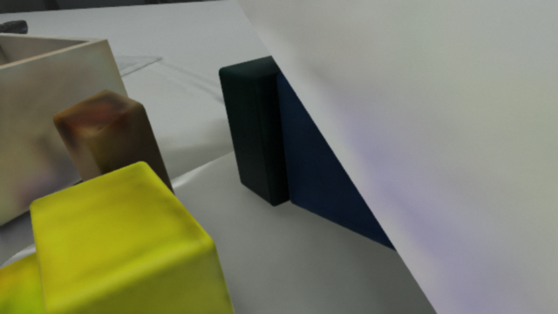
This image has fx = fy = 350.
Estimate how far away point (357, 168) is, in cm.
4.2
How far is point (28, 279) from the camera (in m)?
0.08
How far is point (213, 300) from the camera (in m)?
0.07
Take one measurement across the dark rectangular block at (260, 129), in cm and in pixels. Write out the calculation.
True span ≈ 5.6 cm
Opposite edges: (247, 61), (276, 205)
Span in pixels = sqrt((276 - 247)^2 + (205 - 61)^2) = 147 px
